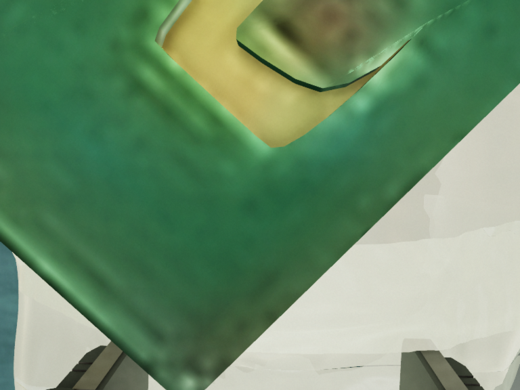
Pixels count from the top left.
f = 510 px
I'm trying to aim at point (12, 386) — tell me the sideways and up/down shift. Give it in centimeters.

10.0 left, then 3.0 down

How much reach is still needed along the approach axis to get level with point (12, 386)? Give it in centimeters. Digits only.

4.1

